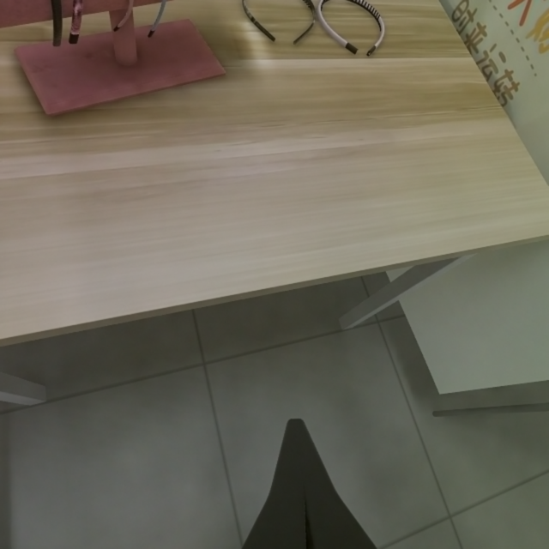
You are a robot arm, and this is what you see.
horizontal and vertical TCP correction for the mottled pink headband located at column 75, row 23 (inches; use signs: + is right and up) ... [-8, 5]
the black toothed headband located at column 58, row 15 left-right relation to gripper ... left
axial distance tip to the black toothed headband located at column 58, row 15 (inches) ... 13
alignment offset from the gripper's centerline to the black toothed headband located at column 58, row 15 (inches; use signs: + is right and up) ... [-8, 6]
